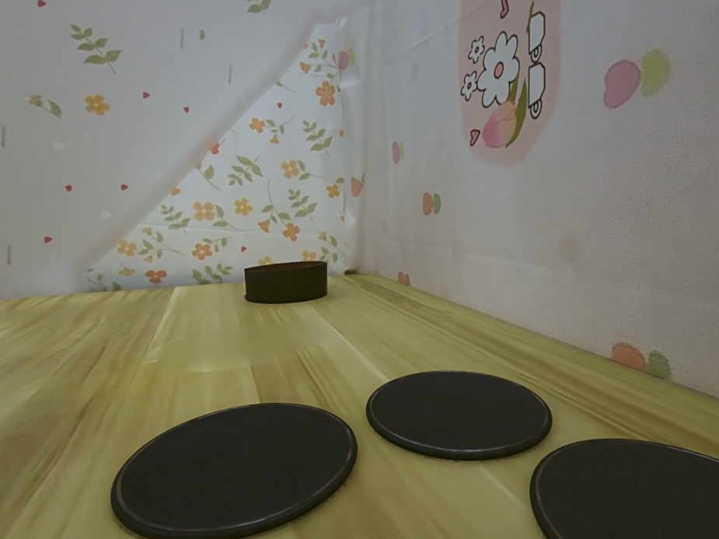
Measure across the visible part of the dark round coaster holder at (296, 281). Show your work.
Real size ≈ 11.1 cm
Edge pixels: (245, 285), (327, 280)
Apparent size = √((327 − 245)² + (285 − 280)²) = 82 px
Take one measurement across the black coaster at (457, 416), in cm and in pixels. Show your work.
Real size ≈ 10.7 cm
Edge pixels: (365, 409), (552, 422)
Apparent size = √((552 − 365)² + (422 − 409)²) = 187 px
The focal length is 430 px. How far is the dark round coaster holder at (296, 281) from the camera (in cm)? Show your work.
Depth = focal length × real size ÷ apparent size = 430 × 11.1 ÷ 82 = 58.2 cm
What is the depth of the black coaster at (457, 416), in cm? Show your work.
Depth = focal length × real size ÷ apparent size = 430 × 10.7 ÷ 187 = 24.6 cm
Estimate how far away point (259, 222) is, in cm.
75.2
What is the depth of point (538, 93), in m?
0.400
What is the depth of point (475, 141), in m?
0.498
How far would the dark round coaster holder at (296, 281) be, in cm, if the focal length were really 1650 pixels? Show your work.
Depth = focal length × real size ÷ apparent size = 1650 × 11.1 ÷ 82 = 223.4 cm
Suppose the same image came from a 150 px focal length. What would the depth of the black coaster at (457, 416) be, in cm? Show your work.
Depth = focal length × real size ÷ apparent size = 150 × 10.7 ÷ 187 = 8.6 cm
